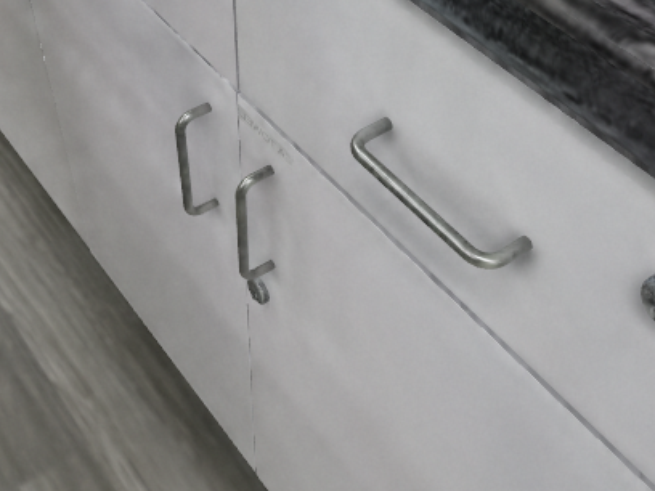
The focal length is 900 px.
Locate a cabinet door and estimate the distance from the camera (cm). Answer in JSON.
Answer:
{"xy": [109, 50], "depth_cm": 78.8}

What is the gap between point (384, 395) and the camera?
0.638 meters

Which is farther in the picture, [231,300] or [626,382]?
[231,300]

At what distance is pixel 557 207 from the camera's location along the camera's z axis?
0.394m

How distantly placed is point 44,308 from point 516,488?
0.919 metres

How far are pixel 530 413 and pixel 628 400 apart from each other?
81 mm

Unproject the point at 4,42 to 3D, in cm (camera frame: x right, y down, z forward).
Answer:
(-39.9, -25.0, 110.5)

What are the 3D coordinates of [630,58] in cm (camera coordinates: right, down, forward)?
(10.6, -6.5, 31.2)

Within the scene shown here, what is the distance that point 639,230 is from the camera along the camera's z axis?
0.359 metres

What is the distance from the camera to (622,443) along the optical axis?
43.6 cm

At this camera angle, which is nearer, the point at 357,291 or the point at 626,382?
the point at 626,382

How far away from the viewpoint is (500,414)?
1.696 feet

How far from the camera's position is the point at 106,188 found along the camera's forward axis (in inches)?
39.75

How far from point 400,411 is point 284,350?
0.164m

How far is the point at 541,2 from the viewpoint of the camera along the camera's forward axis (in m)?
0.333

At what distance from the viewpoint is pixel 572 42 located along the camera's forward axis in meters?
0.328

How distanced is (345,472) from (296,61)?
0.394 m

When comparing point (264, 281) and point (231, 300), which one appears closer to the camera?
point (264, 281)
